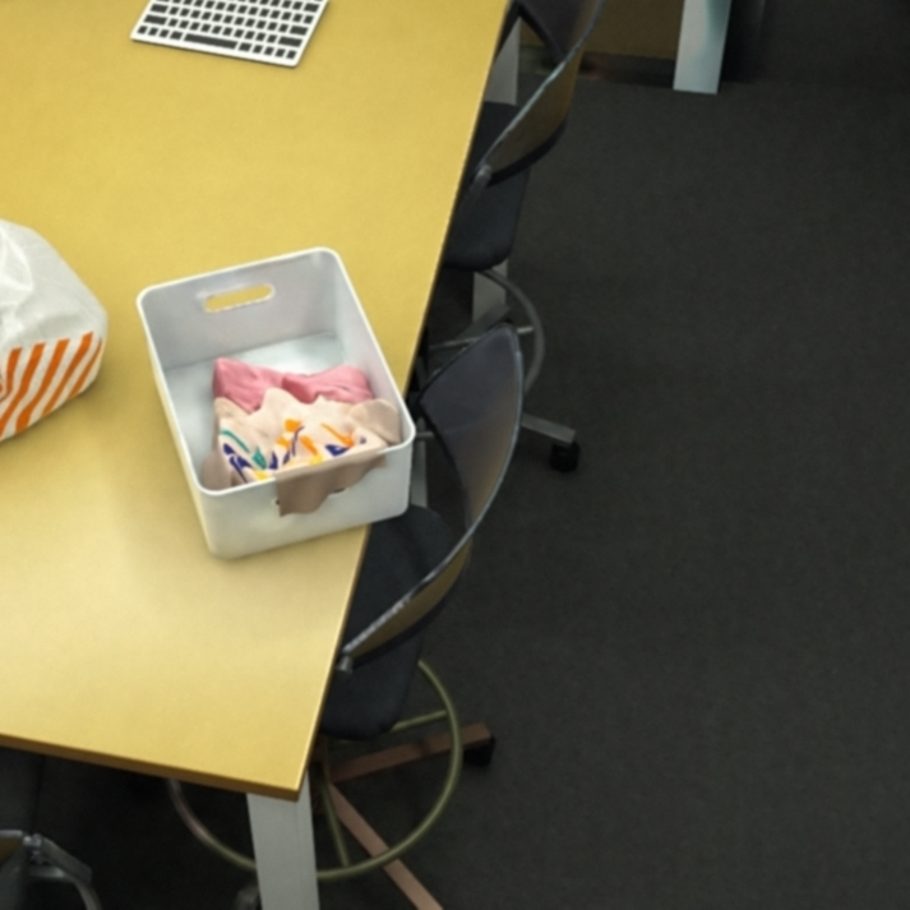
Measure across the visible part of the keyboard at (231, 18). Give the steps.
True size ≈ 30.4 cm
Endpoints: (148, 4), (313, 32)
Size in pixels = √((313 - 148)² + (32 - 4)²) = 167 px
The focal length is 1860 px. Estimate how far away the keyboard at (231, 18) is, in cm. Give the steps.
Distance from the camera = focal length · true size / size in pixels = 1860 · 30.4 / 167 = 338.6 cm
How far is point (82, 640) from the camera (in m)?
2.431
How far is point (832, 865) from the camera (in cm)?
322.1
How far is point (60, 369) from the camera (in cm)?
262.3
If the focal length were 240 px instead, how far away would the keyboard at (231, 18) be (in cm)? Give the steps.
Distance from the camera = focal length · true size / size in pixels = 240 · 30.4 / 167 = 43.7 cm
